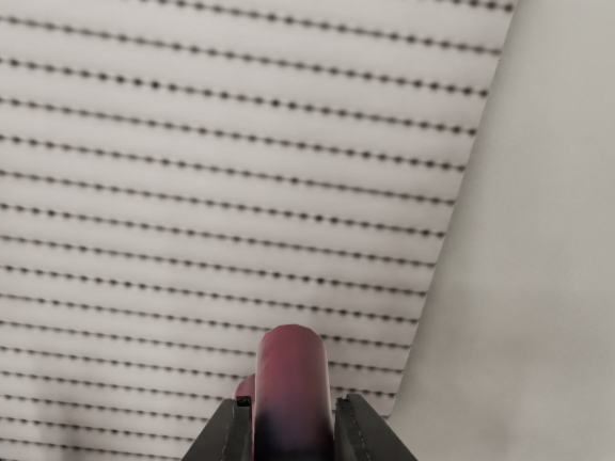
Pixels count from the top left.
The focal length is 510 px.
What is the distance between the camera and the spot at (341, 181)? Tell me briefly.
Answer:
The depth of the spot at (341, 181) is 13.0 cm.
What is the distance between the camera and the spot at (300, 10)? Use a full sentence.
Answer:
From the lens, the spot at (300, 10) is about 11.3 cm away.
Camera-to-spot at (393, 173) range? Use a full sentence.
Answer:
In camera coordinates, the spot at (393, 173) has a depth of 13.0 cm.
Of the spot at (106, 147) and the spot at (609, 263), which one is farther from the camera? Use a full sentence.
Answer:
Ranking the spot at (609, 263) and the spot at (106, 147) by depth, the farther comes out as the spot at (609, 263).
What's the depth of the spot at (136, 264) in this frame? Use a full sentence.
Answer:
From the look of it, the spot at (136, 264) is 13.7 cm from the camera.
